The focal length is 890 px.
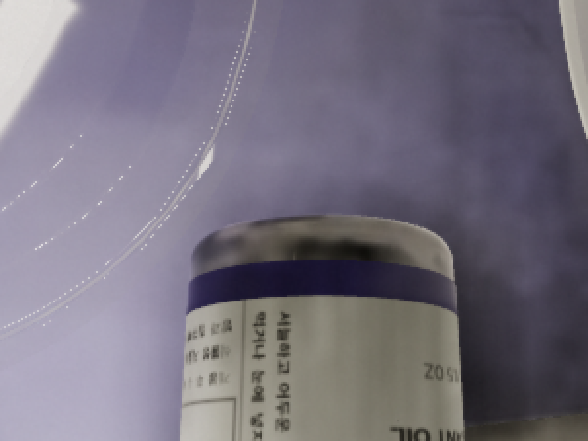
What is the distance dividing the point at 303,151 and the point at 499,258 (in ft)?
0.086

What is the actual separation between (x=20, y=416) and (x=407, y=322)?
51 millimetres

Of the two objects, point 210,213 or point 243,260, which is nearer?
point 243,260

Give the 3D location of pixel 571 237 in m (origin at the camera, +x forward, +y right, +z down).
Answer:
(0.104, 0.033, 0.002)

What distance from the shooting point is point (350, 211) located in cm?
10.5

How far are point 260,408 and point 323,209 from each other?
0.138 feet

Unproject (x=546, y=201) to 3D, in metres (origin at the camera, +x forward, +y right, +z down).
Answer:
(0.105, 0.030, -0.002)

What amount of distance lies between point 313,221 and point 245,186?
3.7cm

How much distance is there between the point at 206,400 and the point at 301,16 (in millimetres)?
59

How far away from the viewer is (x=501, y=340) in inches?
3.97

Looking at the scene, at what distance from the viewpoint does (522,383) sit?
0.100 metres

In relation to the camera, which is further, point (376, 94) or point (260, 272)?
point (376, 94)

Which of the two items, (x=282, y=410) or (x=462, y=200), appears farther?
(x=462, y=200)

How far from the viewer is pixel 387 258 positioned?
7.0 centimetres

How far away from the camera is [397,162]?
0.350 ft

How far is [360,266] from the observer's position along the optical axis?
6.9 cm

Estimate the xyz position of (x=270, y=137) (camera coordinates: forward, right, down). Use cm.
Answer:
(10.8, -0.3, -1.0)

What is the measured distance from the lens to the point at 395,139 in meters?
0.108

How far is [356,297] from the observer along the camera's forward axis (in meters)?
0.068

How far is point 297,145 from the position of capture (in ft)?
0.353
